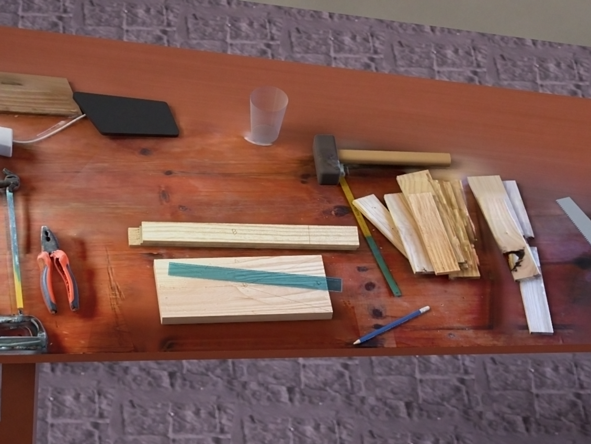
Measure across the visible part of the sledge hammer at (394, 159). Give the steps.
Physical size ≈ 26.7 cm
Opposite edges: (314, 159), (450, 159)
Size in the image = 450 - 314 = 136 px
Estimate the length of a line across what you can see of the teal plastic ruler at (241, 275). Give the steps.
Physical size ≈ 31.3 cm
Opposite edges: (168, 268), (342, 285)
Size in the image = √((342 - 168)² + (285 - 268)²) = 175 px
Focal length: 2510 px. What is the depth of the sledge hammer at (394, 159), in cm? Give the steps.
Depth = focal length × physical size / size in the image = 2510 × 26.7 / 136 = 492.8 cm
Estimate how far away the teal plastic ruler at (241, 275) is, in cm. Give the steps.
Depth = focal length × physical size / size in the image = 2510 × 31.3 / 175 = 448.9 cm
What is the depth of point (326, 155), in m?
4.711
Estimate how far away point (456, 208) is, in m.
4.700
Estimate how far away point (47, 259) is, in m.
4.466
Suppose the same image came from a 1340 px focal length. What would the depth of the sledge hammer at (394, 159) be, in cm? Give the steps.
Depth = focal length × physical size / size in the image = 1340 × 26.7 / 136 = 263.1 cm
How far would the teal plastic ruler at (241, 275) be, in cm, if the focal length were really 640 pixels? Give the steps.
Depth = focal length × physical size / size in the image = 640 × 31.3 / 175 = 114.5 cm
